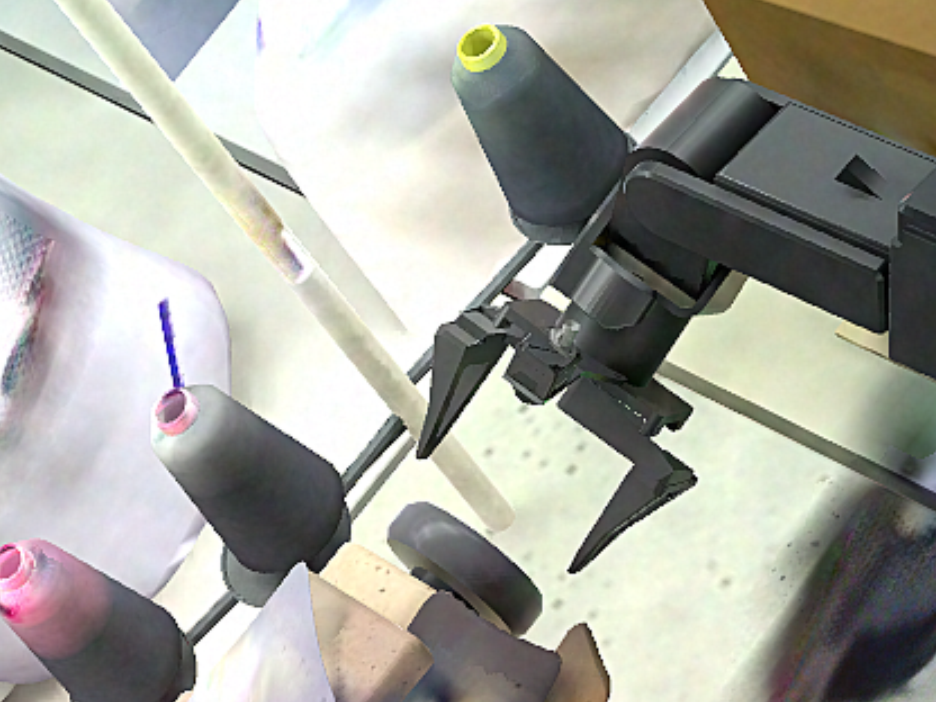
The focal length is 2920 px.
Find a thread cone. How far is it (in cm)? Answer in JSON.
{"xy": [257, 496], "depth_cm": 173.2}
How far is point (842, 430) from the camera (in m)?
1.851
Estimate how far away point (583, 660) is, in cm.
145.6
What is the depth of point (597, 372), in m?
1.455
